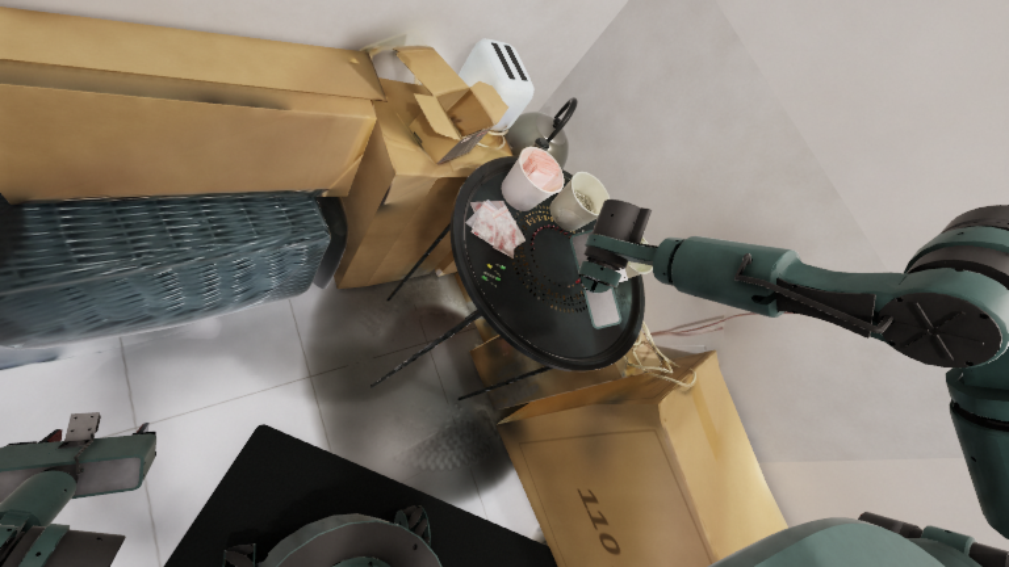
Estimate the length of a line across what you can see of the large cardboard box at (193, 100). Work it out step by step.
True size ~ 32.4 cm
Edge pixels: (193, 30), (193, 199)
Apparent size = 199 - 30 = 169 px
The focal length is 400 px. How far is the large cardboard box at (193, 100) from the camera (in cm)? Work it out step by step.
Distance = focal length * true size / apparent size = 400 * 32.4 / 169 = 76.7 cm
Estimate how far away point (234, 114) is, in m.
0.68
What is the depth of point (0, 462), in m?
0.45
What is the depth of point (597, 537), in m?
1.19
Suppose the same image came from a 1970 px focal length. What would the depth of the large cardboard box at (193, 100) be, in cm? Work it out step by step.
Distance = focal length * true size / apparent size = 1970 * 32.4 / 169 = 377.7 cm
